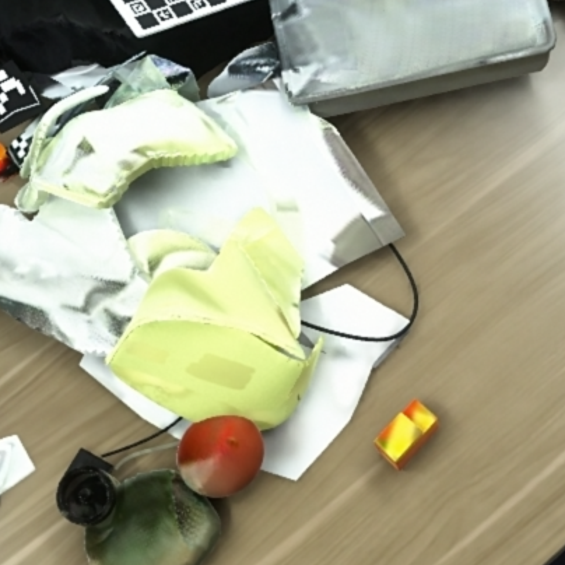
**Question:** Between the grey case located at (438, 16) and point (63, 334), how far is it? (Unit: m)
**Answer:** 0.533

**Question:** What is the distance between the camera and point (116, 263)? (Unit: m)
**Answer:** 1.053

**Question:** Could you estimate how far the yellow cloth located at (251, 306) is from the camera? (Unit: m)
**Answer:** 0.968

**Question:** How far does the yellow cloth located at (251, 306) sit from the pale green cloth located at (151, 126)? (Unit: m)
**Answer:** 0.234

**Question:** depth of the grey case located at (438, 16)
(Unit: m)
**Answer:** 1.085

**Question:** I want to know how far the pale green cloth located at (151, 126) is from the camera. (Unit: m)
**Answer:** 1.055

